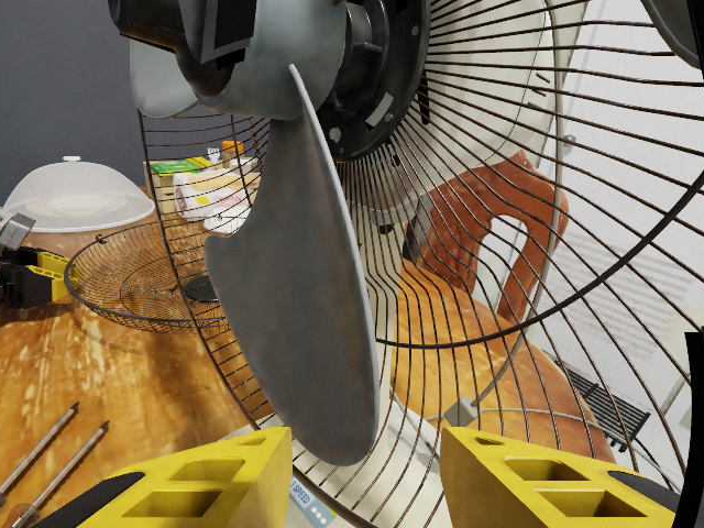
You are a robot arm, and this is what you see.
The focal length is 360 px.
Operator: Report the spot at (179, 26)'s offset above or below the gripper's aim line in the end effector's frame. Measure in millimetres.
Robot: Up by 117 millimetres.
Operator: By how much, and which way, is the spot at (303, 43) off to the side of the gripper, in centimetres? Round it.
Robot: Left by 2 centimetres.
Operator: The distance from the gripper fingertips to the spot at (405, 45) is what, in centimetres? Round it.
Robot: 16 centimetres.
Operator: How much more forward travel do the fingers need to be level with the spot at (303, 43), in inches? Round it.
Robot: 3 inches.
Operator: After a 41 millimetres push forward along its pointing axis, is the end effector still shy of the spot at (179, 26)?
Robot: Yep.
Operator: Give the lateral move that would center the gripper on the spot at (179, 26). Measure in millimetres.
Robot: Left by 62 millimetres.
